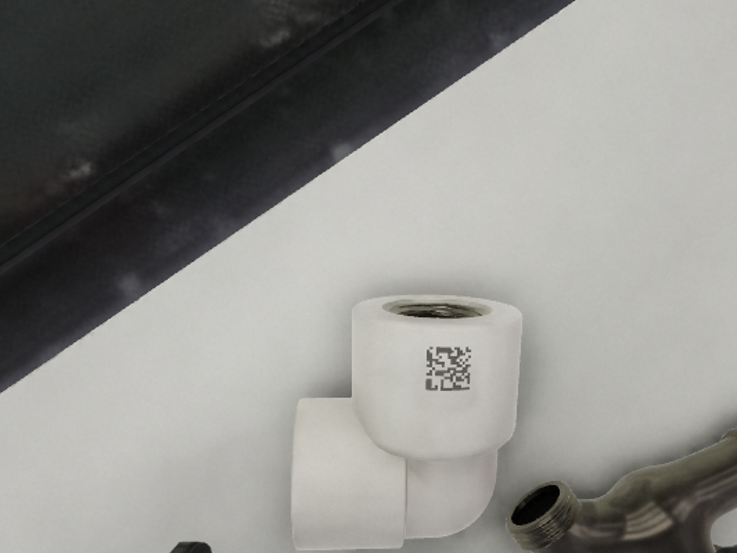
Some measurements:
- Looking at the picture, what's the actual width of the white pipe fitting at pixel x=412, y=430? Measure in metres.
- 0.046 metres
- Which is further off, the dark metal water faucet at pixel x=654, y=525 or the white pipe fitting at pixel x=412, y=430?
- The dark metal water faucet
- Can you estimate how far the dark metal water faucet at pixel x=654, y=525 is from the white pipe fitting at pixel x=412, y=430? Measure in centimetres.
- 7.1 centimetres
